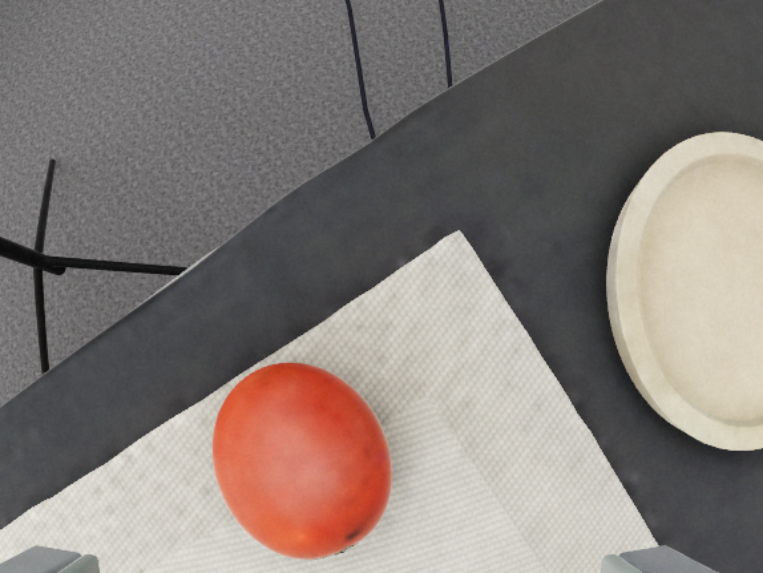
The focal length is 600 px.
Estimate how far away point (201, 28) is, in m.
1.12
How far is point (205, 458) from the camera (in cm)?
20.0
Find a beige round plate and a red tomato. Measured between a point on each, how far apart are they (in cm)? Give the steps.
Beige round plate: at (754, 355), depth ≈ 20.1 cm
Red tomato: at (299, 481), depth ≈ 15.2 cm
Difference across the image ≈ 17.8 cm
Depth difference = 20.1 − 15.2 = 4.9 cm
Total distance = √(difference across the image² + depth difference²) = √(17.8² + 4.9²) = 18.5 cm
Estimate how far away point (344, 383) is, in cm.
17.6
